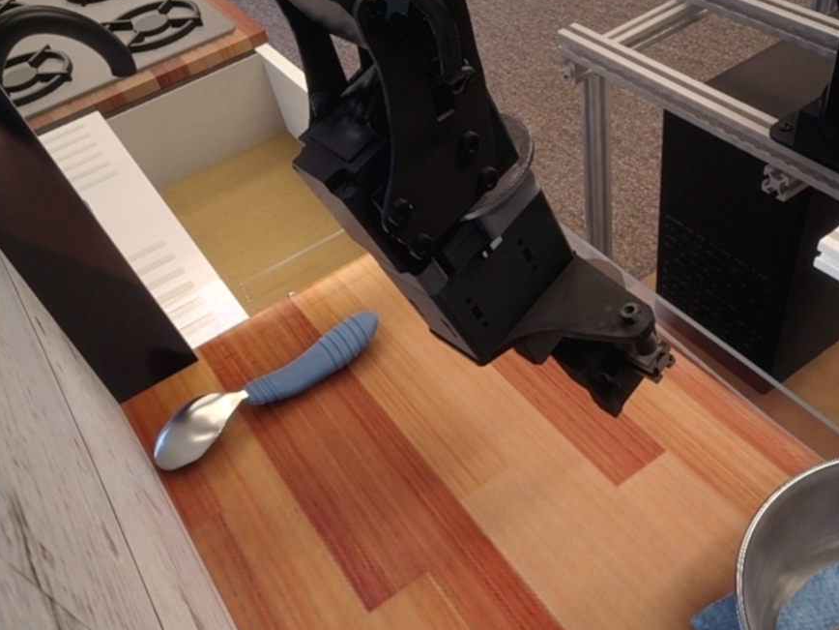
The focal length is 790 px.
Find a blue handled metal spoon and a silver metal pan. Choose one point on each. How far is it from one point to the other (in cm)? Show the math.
Blue handled metal spoon: at (303, 374), depth: about 41.0 cm
Silver metal pan: at (808, 522), depth: about 29.4 cm
Gap in the image plane: about 21.8 cm
Depth gap = 41.0 - 29.4 = 11.6 cm
Straight-line distance = sqrt(gap in the image plane^2 + depth gap^2) = sqrt(21.8^2 + 11.6^2) = 24.7 cm
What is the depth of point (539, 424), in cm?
37.8
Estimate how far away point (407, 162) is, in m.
0.180
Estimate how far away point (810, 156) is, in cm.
49.0
